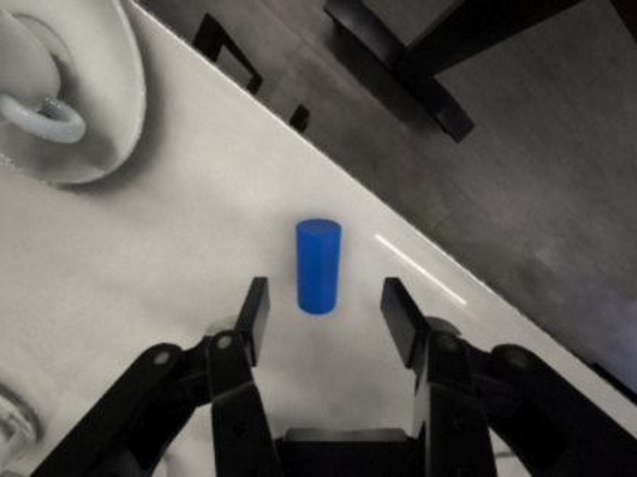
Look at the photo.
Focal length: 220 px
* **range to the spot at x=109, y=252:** 6.4 in
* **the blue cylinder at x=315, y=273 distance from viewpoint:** 5.6 in
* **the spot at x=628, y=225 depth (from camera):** 44.9 in
